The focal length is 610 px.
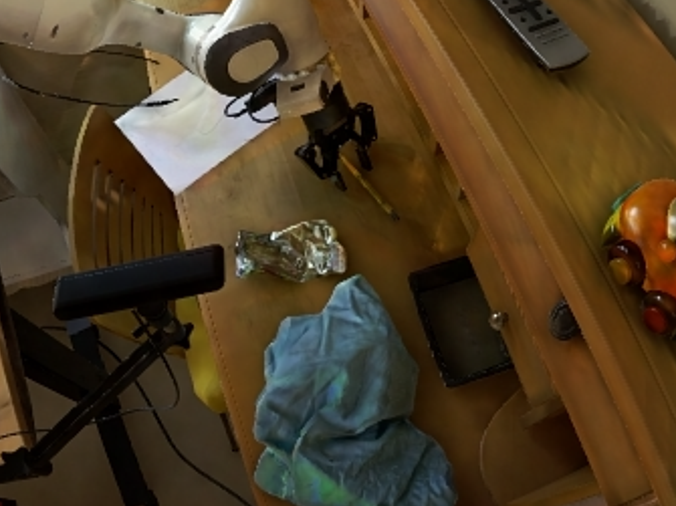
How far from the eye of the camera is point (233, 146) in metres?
1.002

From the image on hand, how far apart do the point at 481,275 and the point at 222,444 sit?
1.072m

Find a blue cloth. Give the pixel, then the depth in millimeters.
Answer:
(340, 456), 701 millimeters

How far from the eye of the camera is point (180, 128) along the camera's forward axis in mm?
1022

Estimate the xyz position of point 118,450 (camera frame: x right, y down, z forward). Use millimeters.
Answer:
(-550, 509, 1436)

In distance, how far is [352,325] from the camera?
0.777m

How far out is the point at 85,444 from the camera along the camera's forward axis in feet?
5.076

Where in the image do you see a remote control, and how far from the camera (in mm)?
(543,39), 506 mm

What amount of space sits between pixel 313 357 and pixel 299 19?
1.409ft

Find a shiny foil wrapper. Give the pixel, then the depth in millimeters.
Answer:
(311, 242), 911 millimeters

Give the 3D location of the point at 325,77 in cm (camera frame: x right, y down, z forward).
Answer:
(-1.6, -23.4, 79.6)

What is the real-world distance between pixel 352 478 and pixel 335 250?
348mm

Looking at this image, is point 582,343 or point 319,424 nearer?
point 582,343

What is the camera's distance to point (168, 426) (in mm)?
1569

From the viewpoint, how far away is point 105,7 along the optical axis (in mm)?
639

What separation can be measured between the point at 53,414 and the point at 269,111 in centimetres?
113.3

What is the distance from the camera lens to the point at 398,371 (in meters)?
0.760

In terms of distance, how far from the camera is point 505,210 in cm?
52.2

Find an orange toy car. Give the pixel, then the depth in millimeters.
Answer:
(646, 246), 403 millimeters

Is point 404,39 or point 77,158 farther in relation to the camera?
point 77,158

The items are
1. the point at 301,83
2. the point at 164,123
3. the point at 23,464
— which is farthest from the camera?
the point at 164,123
